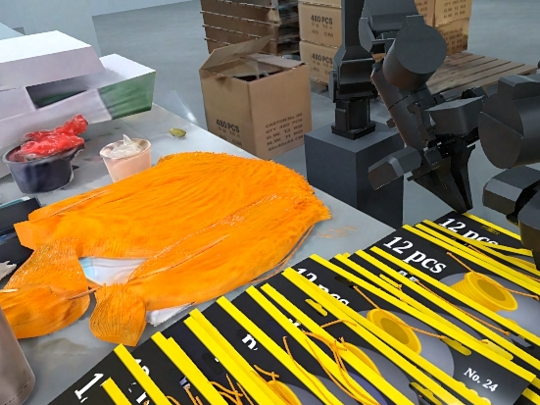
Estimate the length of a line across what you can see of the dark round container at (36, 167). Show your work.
True size ~ 8.2 cm
Endpoints: (14, 180), (58, 155)
Apparent size = sqrt((58 - 14)**2 + (180 - 155)**2) = 51 px
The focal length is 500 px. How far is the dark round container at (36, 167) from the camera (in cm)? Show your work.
Distance from the camera = focal length * true size / apparent size = 500 * 8.2 / 51 = 80.4 cm
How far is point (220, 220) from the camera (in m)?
0.658
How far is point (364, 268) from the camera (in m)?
0.500
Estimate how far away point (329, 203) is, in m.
0.742
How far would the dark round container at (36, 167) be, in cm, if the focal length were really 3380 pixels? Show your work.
Distance from the camera = focal length * true size / apparent size = 3380 * 8.2 / 51 = 543.5 cm
